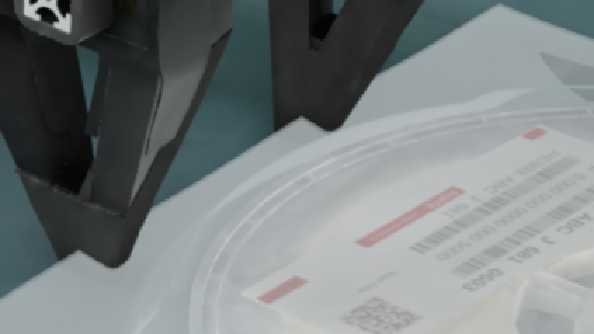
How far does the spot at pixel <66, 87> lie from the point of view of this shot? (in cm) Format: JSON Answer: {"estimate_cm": 63.2}
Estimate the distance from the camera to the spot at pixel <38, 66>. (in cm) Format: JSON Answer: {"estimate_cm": 62.6}
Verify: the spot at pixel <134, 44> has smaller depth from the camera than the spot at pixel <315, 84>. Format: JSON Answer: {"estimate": true}
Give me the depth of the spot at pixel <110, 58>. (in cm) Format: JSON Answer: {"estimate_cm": 59.3}
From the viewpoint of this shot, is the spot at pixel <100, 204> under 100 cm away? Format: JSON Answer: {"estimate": true}
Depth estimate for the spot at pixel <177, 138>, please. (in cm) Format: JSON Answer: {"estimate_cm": 62.2}
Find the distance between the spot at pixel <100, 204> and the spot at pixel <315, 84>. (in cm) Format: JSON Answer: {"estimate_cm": 8.3}
